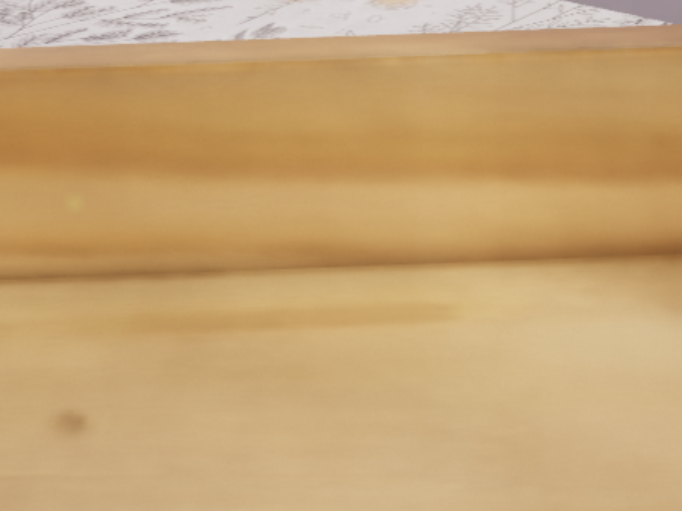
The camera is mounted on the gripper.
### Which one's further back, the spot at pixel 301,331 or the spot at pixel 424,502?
The spot at pixel 301,331

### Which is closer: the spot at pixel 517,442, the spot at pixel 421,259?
The spot at pixel 517,442

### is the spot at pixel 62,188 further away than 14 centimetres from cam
Yep

